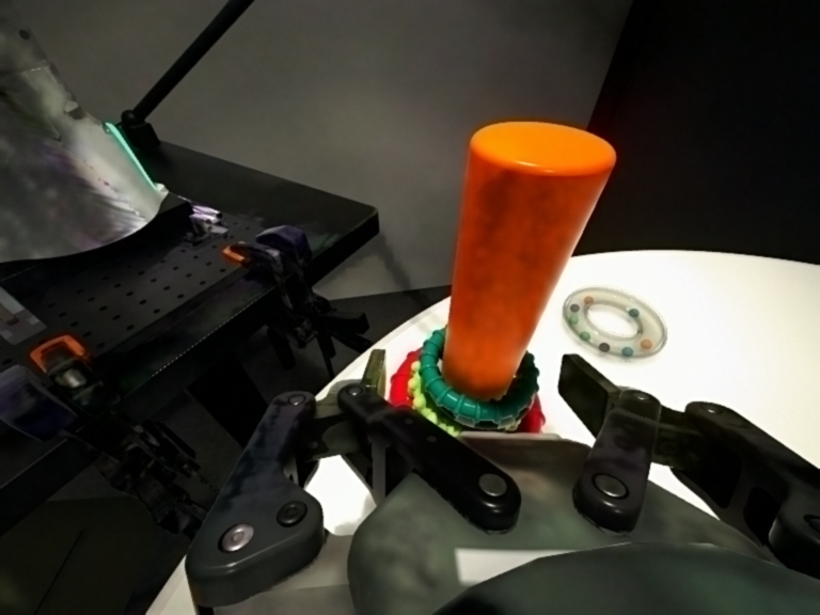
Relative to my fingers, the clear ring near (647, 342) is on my right.
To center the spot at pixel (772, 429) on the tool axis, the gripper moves 0.227 m right and 0.073 m down.
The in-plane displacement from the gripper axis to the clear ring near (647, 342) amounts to 0.158 m right and 0.024 m down.
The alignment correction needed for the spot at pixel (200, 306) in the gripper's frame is 0.261 m left and 0.022 m down.
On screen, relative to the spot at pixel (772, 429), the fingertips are higher.
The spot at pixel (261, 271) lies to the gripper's left.
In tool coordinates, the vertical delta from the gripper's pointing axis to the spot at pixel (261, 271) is 0.008 m up.
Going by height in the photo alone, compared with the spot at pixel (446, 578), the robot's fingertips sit higher.
